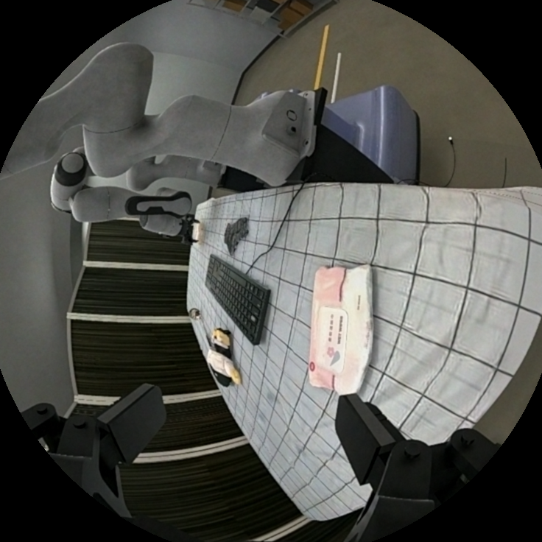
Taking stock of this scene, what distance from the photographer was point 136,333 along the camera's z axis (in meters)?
1.110

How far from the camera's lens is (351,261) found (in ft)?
0.773

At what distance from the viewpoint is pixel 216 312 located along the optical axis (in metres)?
0.694

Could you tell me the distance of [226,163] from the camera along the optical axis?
1.016ft

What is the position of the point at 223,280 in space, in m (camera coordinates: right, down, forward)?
(-0.140, 0.027, 0.577)

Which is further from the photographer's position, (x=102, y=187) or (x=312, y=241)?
(x=102, y=187)

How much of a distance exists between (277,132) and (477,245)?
31.2cm

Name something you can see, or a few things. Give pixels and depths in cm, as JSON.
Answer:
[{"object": "black keyboard", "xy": [224, 282], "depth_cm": 56.9}, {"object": "dark grey knitted glove", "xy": [232, 241], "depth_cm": 55.3}]

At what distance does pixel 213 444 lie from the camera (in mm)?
662

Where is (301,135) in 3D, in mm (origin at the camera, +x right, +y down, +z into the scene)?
(54, -240, 292)

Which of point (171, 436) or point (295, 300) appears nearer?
point (295, 300)

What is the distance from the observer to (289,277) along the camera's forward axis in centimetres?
34.2

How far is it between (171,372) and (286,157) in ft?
4.718

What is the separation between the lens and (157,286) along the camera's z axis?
4.697 ft

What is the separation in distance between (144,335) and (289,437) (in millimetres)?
1239

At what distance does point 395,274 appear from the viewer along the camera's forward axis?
0.606 feet

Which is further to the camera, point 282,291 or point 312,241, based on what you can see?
point 282,291

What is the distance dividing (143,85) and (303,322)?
0.434 meters
